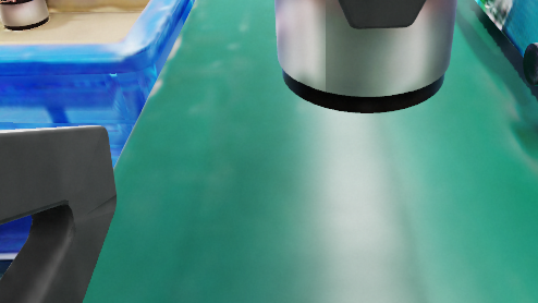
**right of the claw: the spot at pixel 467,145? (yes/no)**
yes

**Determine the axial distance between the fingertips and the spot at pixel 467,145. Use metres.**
around 0.133 m

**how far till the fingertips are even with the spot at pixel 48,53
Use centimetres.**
around 21.6 cm

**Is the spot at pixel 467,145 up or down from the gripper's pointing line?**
down

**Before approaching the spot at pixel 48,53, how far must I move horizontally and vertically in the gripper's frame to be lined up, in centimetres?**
left 15.7 cm and down 4.2 cm

